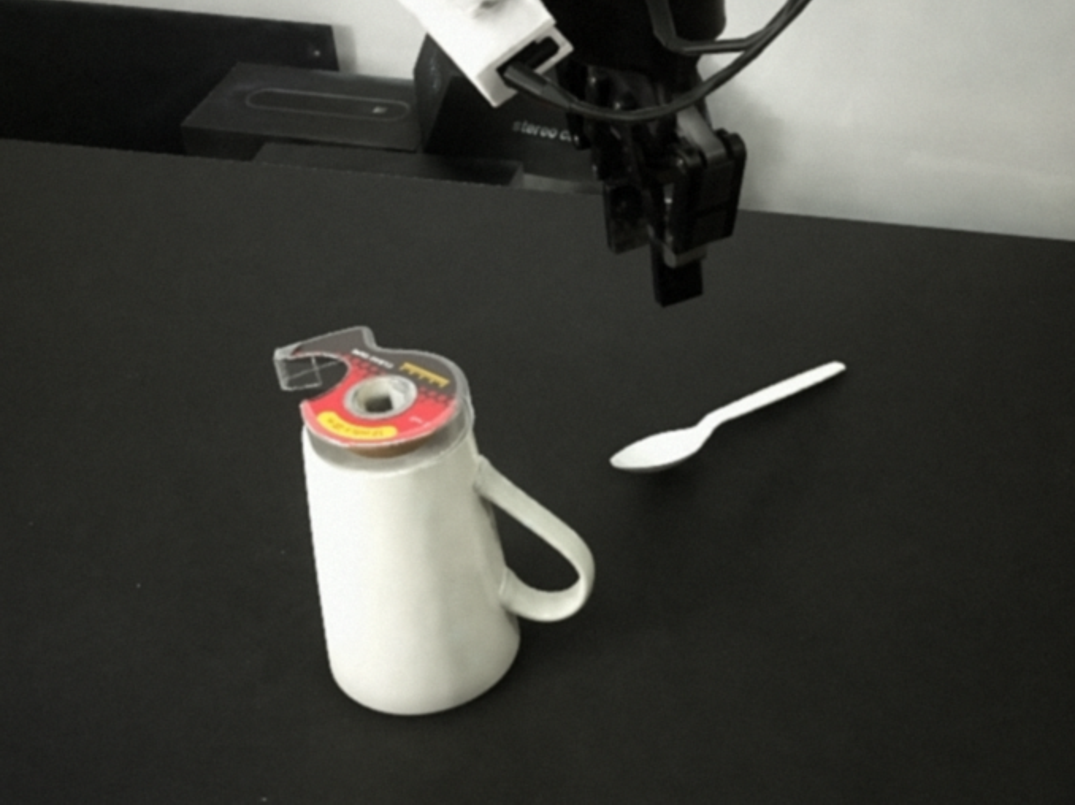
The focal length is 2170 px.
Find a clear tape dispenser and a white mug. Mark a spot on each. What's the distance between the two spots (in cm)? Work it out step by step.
Clear tape dispenser: pixel (390, 427), depth ≈ 86.9 cm
White mug: pixel (435, 563), depth ≈ 89.6 cm
Offset in the image plane ≈ 5.9 cm
Depth offset = 89.6 - 86.9 = 2.7 cm
Total distance = √(offset in the image plane² + depth offset²) = √(5.9² + 2.7²) = 6.5 cm
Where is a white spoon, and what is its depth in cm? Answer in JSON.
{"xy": [671, 450], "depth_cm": 106.9}
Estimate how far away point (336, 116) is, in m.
1.638
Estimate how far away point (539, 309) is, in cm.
118.1
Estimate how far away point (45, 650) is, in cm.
99.0
